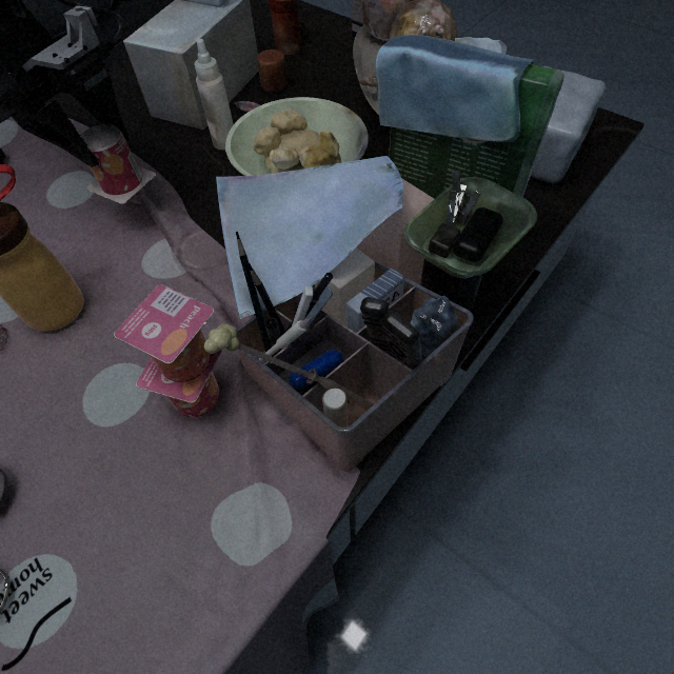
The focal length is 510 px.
Check if the yoghurt cup @ (126, 181) is closer to camera than point (155, 478). No.
is the yellow drinking bottle @ (35, 285) closer than 260 millimetres to the camera No.
I'd like the distance from the camera to the light blue cloth @ (490, 110). 480 millimetres.
how much farther is point (344, 138) compared to point (92, 499) 237 millimetres.
Depth to point (354, 119), please. 699 millimetres.
How far off is point (142, 180) from whoever took this picture? 628 millimetres.
Relative to the camera, is point (310, 400) nearer than point (355, 628)? Yes.
